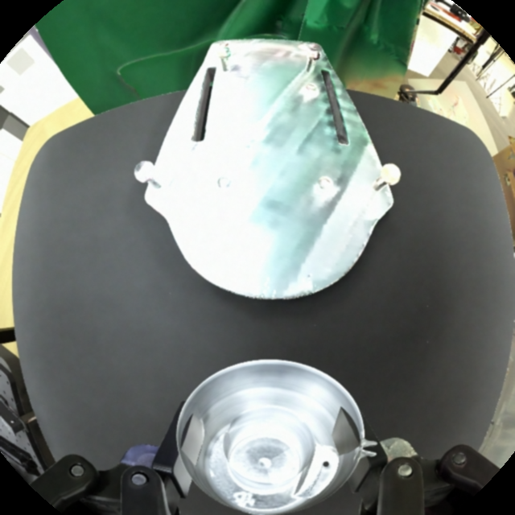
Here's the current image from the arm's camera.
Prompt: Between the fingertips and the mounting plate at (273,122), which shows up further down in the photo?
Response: the fingertips

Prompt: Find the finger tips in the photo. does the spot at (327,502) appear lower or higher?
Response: lower

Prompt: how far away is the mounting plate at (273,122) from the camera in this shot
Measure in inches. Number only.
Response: 5.9

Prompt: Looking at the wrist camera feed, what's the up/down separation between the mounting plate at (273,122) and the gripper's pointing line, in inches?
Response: 6.5 up

